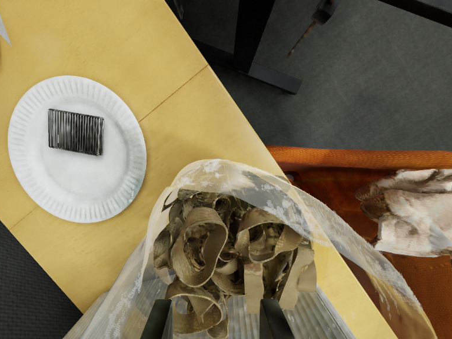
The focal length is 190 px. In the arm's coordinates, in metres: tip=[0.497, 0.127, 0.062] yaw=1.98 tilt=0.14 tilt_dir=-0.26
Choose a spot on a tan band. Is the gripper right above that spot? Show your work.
Tan band: at (288, 293)
Where the gripper would land: (219, 235)
Gap right in the picture ≈ 0.050 m
Gap up in the picture ≈ -0.031 m
Picture right, in the arm's axes = (cos(yaw), sin(yaw)) = (cos(1.98), sin(1.98)) = (-0.398, 0.917)
Picture up, in the arm's axes = (-sin(yaw), cos(yaw)) = (-0.917, -0.398)
Move = gap right × picture right + gap up × picture up = 0.050 × (-0.398, 0.917) + (-0.031) × (-0.917, -0.398) = (0.009, 0.058) m
Target = tip + move = (0.497, 0.127) + (0.009, 0.058) = (0.506, 0.185) m
Length of the move = √(0.009² + 0.058²) = 0.059 m
Lined up (within 0.02 m)? 0.059 ≥ 0.02, so no
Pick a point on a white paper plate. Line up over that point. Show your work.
White paper plate: at (82, 180)
Where the gripper would land: (219, 235)
Gap right in the picture ≈ -0.231 m
Gap up in the picture ≈ 0.008 m
Picture right, in the arm's axes = (cos(yaw), sin(yaw)) = (cos(1.98), sin(1.98)) = (-0.398, 0.917)
Picture up, in the arm's axes = (-sin(yaw), cos(yaw)) = (-0.917, -0.398)
Move = gap right × picture right + gap up × picture up = -0.231 × (-0.398, 0.917) + 0.008 × (-0.917, -0.398) = (0.085, -0.215) m
Target = tip + move = (0.497, 0.127) + (0.085, -0.215) = (0.582, -0.088) m
Length of the move = √(0.085² + (-0.215)²) = 0.231 m
Lined up before the move (within 0.02 m)? 0.231 ≥ 0.02, so no
